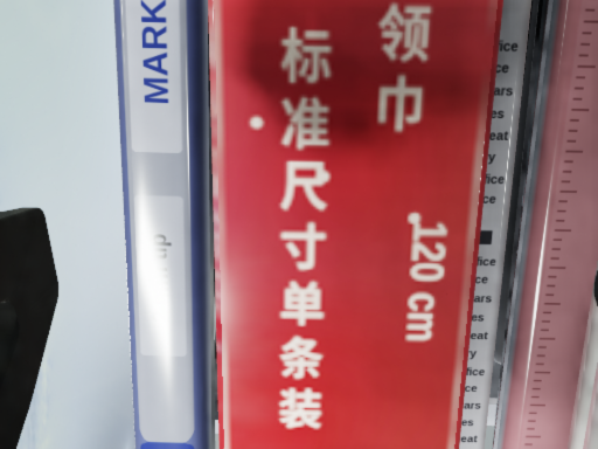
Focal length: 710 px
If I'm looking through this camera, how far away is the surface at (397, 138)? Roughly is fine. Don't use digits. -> Fifteen centimetres
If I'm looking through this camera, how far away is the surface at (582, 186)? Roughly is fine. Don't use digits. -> Seventeen centimetres
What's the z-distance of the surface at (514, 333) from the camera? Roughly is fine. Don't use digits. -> Nineteen centimetres
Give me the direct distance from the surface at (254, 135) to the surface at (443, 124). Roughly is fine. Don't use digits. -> Four centimetres
